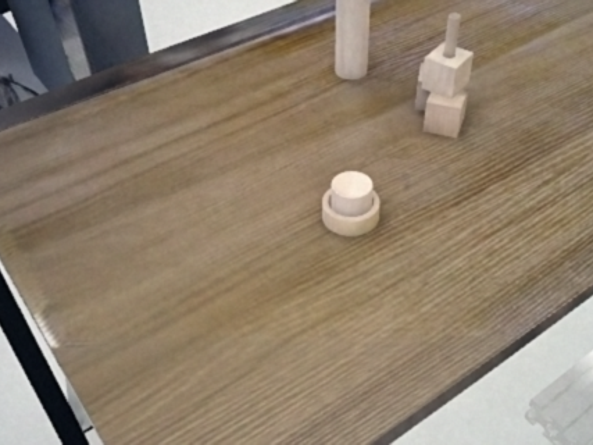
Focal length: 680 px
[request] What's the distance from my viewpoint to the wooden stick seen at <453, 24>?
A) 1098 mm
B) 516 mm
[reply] B
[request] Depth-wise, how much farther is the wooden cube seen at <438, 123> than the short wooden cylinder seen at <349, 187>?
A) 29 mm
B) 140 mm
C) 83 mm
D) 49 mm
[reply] C
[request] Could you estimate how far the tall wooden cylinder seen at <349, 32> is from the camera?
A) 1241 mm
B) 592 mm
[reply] B
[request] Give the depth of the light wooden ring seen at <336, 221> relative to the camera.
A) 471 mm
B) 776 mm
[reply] A
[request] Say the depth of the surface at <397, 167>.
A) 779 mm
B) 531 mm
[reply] B
